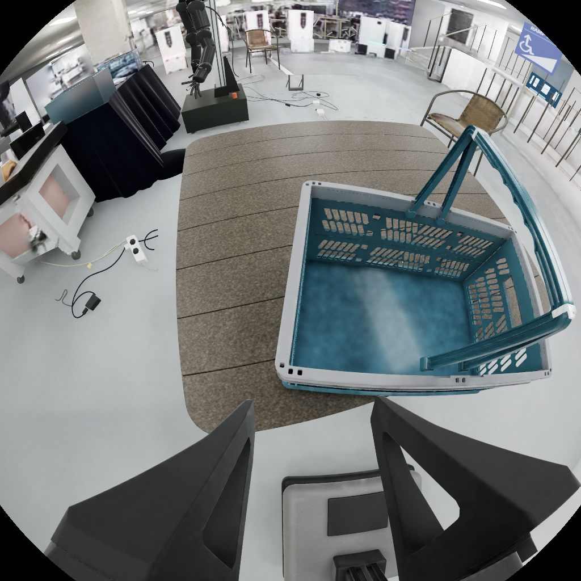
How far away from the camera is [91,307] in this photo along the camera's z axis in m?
1.024

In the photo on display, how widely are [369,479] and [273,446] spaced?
377 mm

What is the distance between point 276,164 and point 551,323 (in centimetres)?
53.1

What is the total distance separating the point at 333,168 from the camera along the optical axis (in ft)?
1.596

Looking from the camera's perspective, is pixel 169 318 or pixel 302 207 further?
pixel 169 318

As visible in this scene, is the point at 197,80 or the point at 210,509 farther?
the point at 197,80

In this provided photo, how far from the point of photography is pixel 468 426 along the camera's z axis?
2.633 feet

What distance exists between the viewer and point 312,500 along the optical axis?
22.31 inches

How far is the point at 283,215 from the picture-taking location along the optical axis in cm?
42.3

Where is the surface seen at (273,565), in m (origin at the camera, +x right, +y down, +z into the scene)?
(-0.070, 1.115, 0.560)

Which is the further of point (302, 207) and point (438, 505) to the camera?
point (438, 505)

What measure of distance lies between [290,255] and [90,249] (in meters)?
1.555

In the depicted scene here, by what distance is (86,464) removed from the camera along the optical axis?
2.273 feet

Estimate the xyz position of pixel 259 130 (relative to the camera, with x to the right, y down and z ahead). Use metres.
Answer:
(-0.082, -0.424, 0.565)

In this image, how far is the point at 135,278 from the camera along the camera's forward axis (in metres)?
1.131

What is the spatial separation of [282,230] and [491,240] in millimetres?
326

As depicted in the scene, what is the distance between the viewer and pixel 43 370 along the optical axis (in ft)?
2.869
